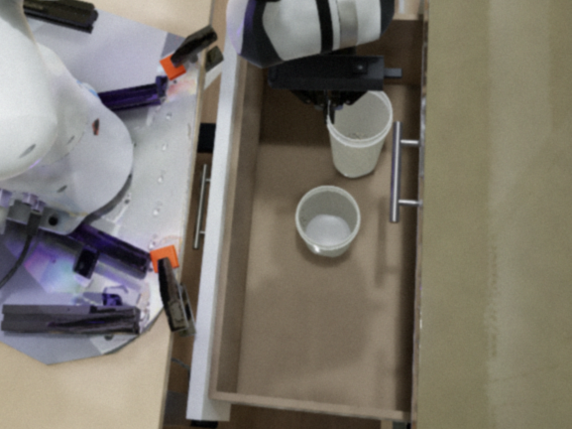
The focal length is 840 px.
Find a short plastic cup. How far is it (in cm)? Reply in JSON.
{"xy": [333, 228], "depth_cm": 132.3}
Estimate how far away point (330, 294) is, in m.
1.298
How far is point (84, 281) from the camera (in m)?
1.004
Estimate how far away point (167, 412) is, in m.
1.103
